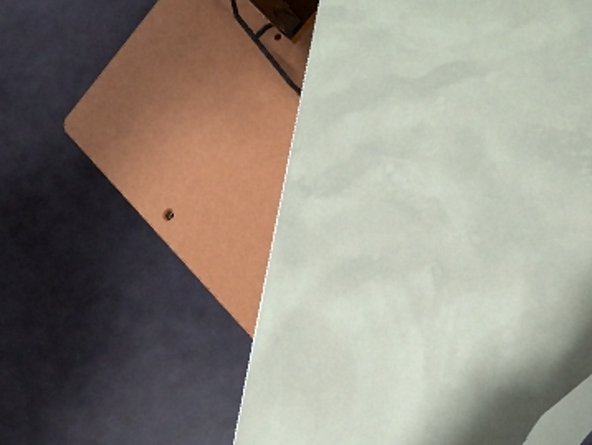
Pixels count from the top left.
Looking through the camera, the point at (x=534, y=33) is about 220 millimetres away.
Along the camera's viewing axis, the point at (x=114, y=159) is 805 millimetres out.
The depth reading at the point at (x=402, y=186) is 227 millimetres.
